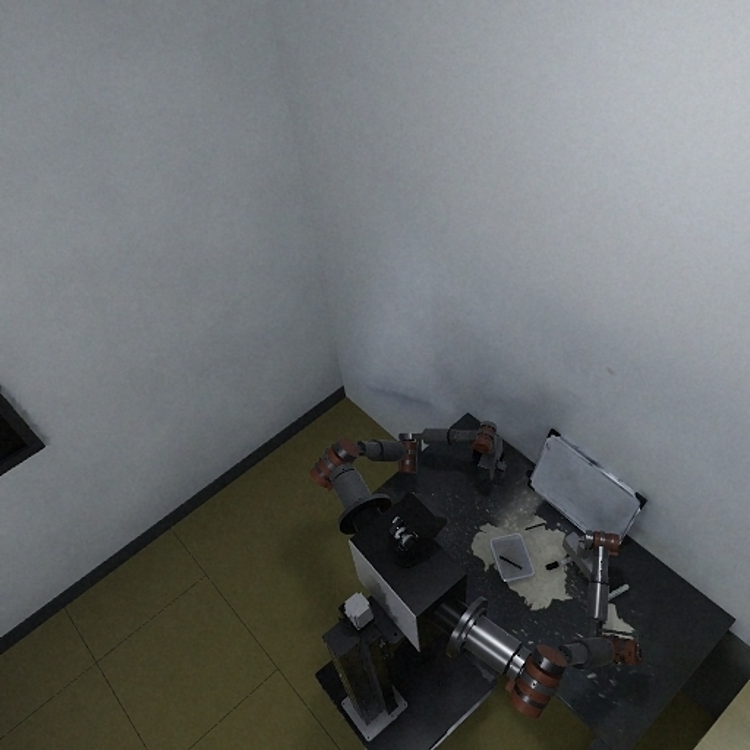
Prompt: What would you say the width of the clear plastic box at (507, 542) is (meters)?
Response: ~0.11 meters.

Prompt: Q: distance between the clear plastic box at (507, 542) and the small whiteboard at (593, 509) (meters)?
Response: ~0.33 meters.

